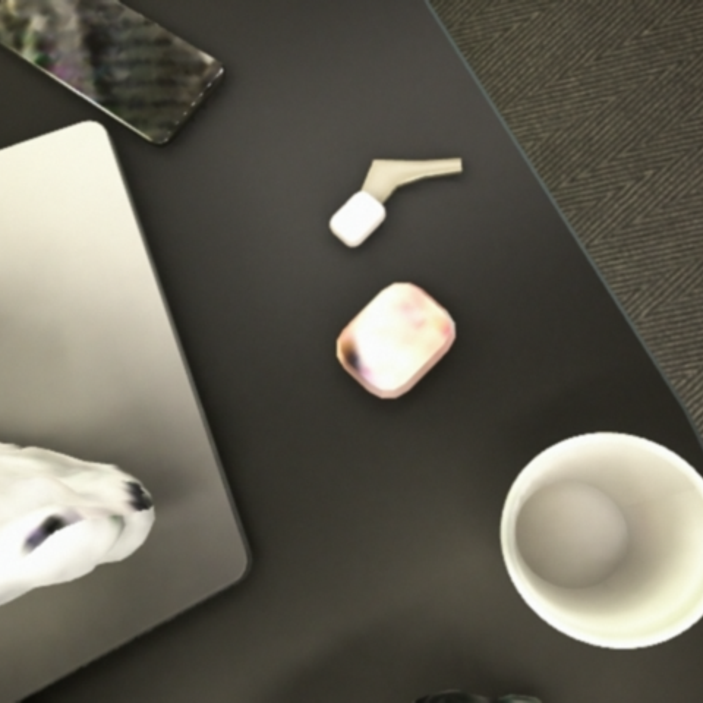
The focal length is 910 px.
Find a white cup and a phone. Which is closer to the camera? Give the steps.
White cup: at (615, 501), depth ≈ 46.7 cm
Phone: at (147, 72), depth ≈ 56.3 cm
Comparison: 46.7 < 56.3
Closer: white cup
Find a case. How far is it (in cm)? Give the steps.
Position in the image: (404, 352)
Edge pixels: (356, 379), (434, 300)
Apparent size = √((434 - 356)² + (379 - 300)²) = 111 px
Real size ≈ 5.9 cm
Distance from the camera = focal length × real size / apparent size = 910 × 5.9 / 111 = 48.4 cm
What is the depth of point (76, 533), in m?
0.369
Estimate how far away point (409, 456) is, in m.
0.501
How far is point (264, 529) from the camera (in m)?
0.509
